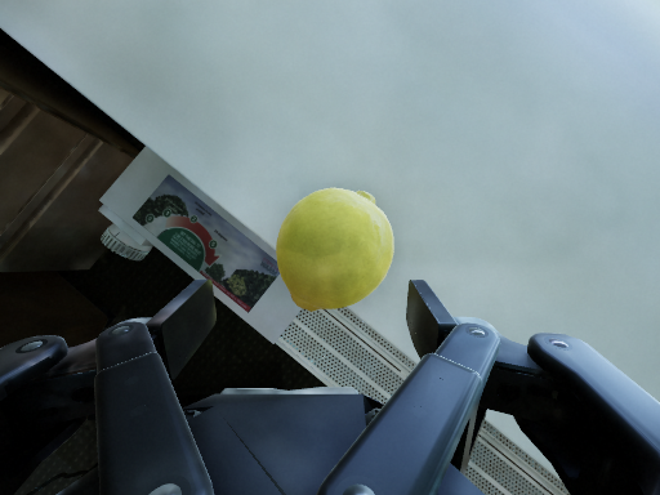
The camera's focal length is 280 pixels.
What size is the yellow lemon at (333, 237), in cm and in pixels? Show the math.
True size: about 6.6 cm
Edges: (328, 188), (341, 307)
Size in pixels = sqrt((341 - 328)^2 + (307 - 188)^2) = 120 px
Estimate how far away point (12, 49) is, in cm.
97.8
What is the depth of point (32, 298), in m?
0.76
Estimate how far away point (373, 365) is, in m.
0.36
